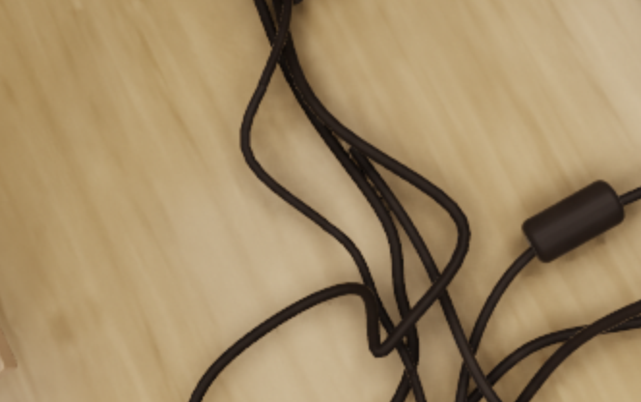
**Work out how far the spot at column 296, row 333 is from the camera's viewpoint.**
Depth: 26.8 centimetres.

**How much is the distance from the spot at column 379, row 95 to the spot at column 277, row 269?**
About 6.9 centimetres, straight-line.

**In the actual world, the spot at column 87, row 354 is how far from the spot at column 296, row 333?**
Looks like 7.6 centimetres.

